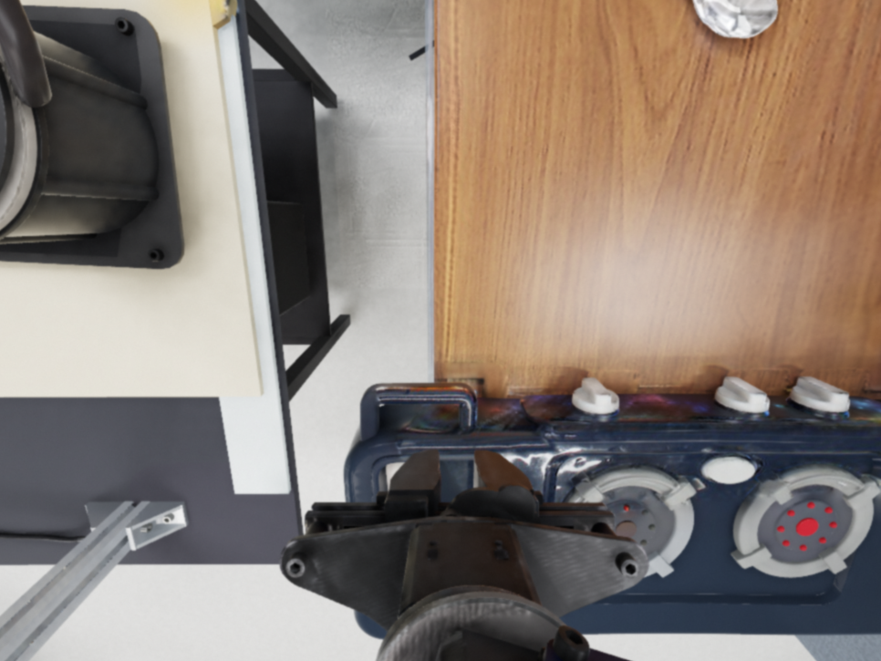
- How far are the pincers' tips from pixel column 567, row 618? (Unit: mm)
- approximately 175mm
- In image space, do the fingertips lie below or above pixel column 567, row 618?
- above
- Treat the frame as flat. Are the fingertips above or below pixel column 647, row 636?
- above
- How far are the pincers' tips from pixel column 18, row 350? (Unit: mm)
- approximately 293mm
